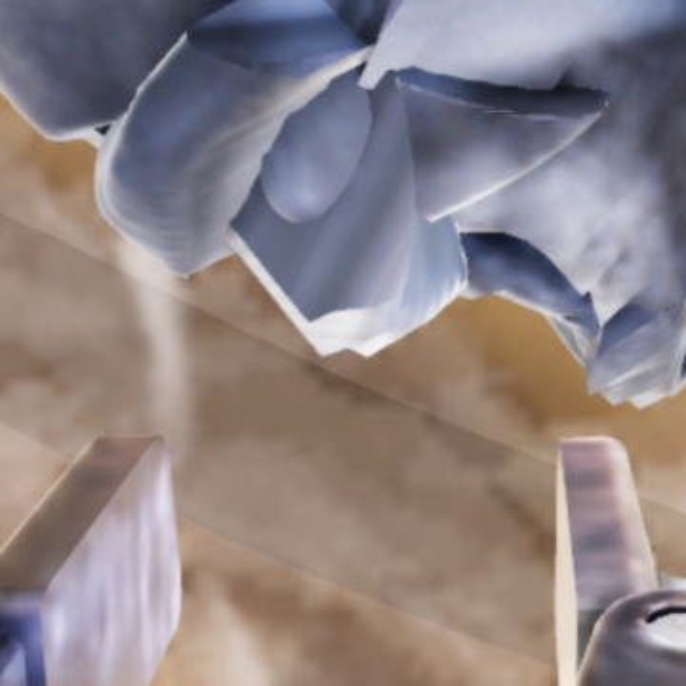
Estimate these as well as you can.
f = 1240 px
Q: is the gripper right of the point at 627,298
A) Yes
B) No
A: B
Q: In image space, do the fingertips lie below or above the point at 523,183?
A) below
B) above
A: A
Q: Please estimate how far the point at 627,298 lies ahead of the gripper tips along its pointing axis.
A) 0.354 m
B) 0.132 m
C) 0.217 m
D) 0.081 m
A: D
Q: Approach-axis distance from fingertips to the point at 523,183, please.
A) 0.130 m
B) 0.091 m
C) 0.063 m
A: C
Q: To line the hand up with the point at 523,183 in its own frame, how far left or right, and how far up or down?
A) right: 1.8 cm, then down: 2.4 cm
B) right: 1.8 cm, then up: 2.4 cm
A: B
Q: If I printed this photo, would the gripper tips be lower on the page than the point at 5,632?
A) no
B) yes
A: A
